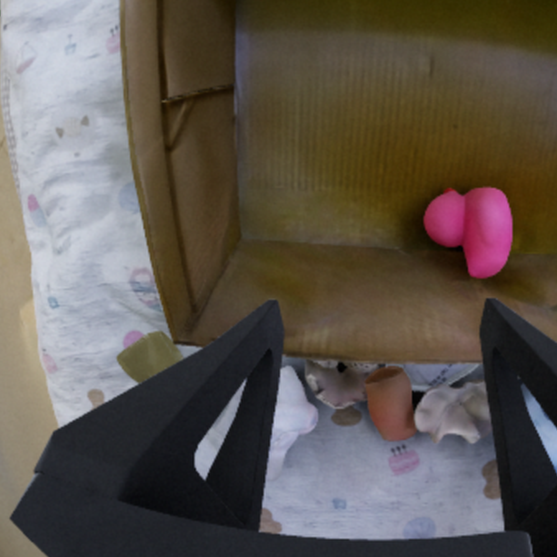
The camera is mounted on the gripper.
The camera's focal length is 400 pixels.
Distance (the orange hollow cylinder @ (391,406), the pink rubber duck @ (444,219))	114 mm
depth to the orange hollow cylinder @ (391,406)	221 mm
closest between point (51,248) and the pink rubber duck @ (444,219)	the pink rubber duck @ (444,219)
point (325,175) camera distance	215 mm
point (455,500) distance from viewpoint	229 mm
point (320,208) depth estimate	224 mm
